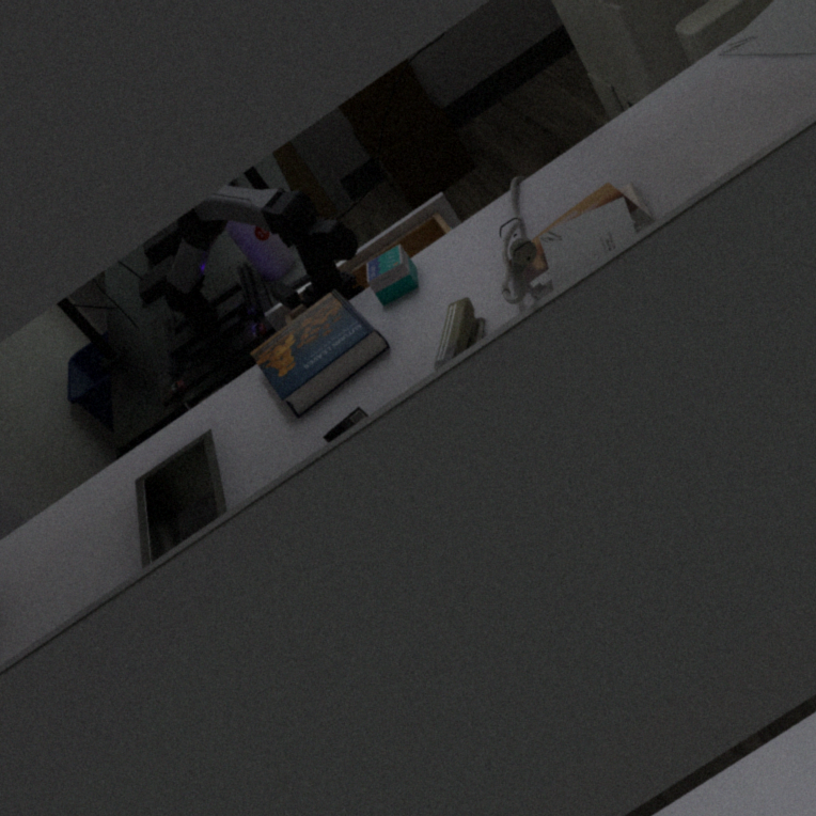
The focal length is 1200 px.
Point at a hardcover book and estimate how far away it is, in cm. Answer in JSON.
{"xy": [329, 331], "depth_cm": 202.9}
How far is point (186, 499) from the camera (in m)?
2.14
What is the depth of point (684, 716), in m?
2.10
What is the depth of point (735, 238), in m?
1.63
